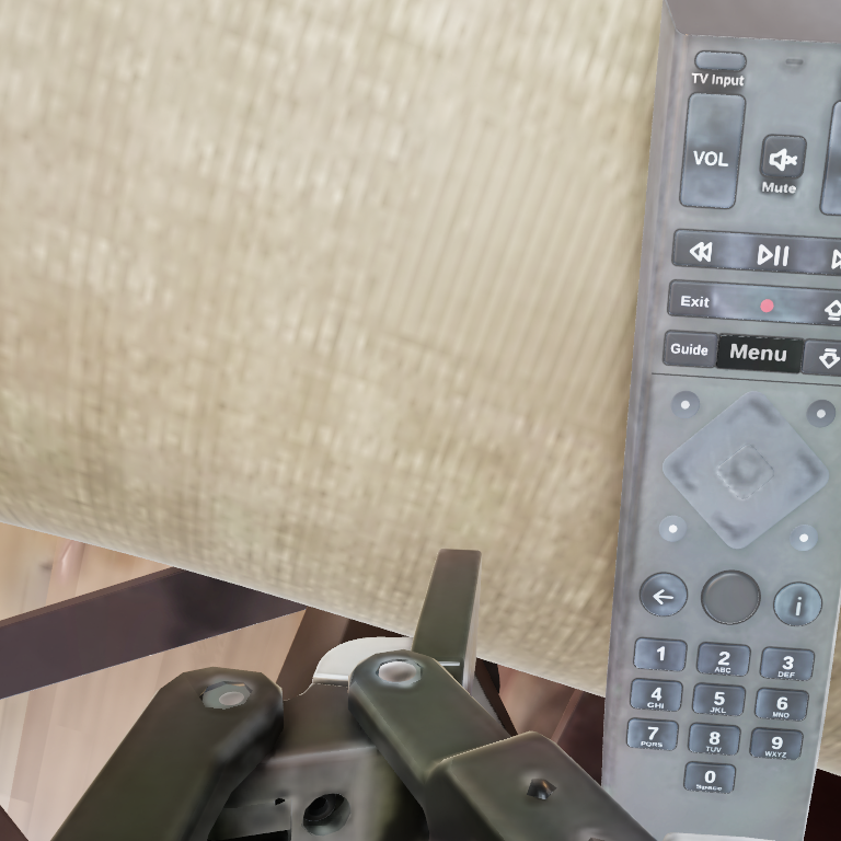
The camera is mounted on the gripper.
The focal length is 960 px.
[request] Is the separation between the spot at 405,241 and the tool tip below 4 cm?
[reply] No.
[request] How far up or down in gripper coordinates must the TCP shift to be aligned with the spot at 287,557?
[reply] Go 22 mm down.
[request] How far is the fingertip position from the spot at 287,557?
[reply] I estimate 112 mm.
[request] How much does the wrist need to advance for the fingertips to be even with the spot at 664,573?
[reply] The spot at 664,573 is 25 mm ahead.
